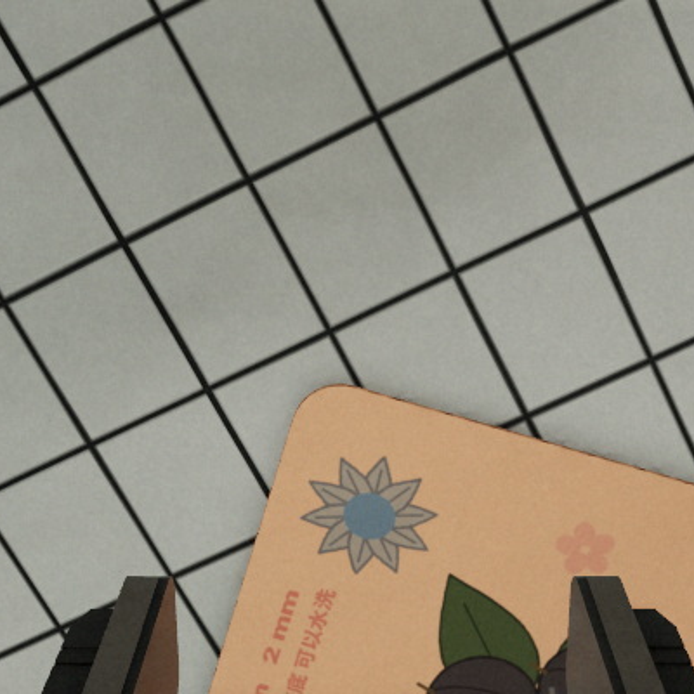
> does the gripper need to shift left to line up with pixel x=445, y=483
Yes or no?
No
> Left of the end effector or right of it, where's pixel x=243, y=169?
Left!
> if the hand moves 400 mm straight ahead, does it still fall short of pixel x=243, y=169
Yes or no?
No
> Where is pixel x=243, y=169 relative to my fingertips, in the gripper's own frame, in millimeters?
Move 34 mm left, 39 mm up and 169 mm forward.
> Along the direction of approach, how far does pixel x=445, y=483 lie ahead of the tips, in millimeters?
165 mm along the approach axis.
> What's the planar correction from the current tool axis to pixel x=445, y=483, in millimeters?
It's 21 mm right and 51 mm down.
